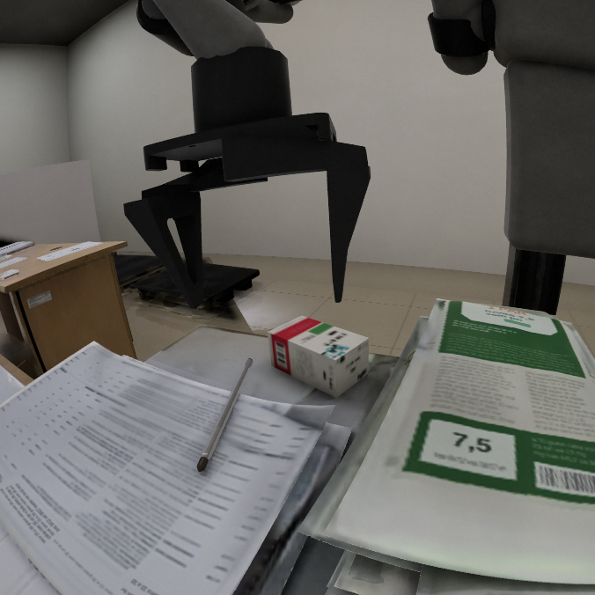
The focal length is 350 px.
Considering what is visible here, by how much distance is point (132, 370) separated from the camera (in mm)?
331

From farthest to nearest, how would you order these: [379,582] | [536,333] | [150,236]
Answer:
[536,333]
[150,236]
[379,582]

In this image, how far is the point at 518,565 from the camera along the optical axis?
0.227 ft

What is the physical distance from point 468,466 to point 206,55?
0.224m

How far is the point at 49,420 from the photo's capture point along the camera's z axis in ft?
0.820

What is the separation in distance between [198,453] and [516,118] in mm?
533

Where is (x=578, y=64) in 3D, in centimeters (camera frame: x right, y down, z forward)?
(37.2, -31.7, 28.7)

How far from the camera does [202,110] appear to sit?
162 mm

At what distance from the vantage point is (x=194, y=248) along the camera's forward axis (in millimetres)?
224

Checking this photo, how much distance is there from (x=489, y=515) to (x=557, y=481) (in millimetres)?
35

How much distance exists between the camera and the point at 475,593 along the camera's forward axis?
0.071 metres

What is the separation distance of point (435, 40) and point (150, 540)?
0.661 meters

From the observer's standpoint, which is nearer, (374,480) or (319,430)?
(374,480)

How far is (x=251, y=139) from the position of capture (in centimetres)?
15.6

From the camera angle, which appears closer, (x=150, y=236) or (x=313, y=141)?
(x=313, y=141)

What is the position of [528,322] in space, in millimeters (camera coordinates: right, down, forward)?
(173, 19, 223)

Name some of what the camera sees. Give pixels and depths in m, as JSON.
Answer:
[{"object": "white printed list", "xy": [170, 534], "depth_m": 0.162}]

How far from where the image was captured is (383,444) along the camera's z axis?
5.14 inches
